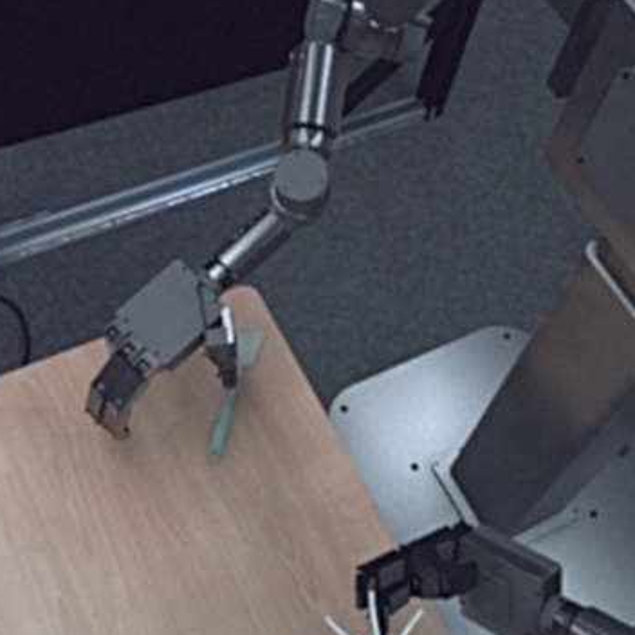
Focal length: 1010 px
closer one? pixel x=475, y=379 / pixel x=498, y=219 pixel x=475, y=379
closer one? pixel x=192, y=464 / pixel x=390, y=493 pixel x=192, y=464
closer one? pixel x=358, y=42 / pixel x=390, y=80 pixel x=358, y=42
